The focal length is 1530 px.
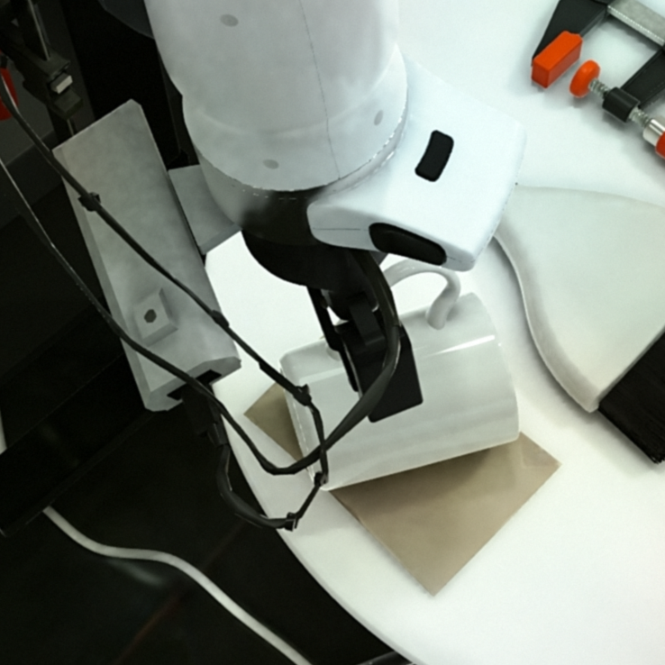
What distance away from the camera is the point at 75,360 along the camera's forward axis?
1797 millimetres

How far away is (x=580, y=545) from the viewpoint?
35.04 inches

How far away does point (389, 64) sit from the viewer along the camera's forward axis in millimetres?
563

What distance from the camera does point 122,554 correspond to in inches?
65.62

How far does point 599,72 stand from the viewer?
1.036 m

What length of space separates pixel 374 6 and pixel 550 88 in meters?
0.559

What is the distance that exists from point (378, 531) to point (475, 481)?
0.216 feet

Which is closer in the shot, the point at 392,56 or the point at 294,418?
the point at 392,56

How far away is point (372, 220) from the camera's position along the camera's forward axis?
58.9 cm

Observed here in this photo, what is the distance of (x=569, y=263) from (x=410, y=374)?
289mm

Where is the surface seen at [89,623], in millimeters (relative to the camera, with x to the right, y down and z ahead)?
(-261, 312, 1640)

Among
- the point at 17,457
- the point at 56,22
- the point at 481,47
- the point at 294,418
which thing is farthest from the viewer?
the point at 17,457

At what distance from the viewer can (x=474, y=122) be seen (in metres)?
0.603

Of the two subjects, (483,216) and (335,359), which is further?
(335,359)

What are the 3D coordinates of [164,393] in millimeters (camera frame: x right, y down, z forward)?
(-67, 24, 611)

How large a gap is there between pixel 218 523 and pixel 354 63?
47.87 inches

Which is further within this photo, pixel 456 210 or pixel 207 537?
pixel 207 537

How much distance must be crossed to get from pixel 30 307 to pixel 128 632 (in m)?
0.373

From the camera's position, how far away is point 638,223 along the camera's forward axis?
960 mm

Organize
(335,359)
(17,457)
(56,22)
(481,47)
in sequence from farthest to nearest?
(17,457) → (56,22) → (481,47) → (335,359)

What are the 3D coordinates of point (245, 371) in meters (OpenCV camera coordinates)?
(-0.054, 0.024, 0.955)

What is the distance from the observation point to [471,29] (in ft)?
3.537

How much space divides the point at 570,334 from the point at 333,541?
0.190 m
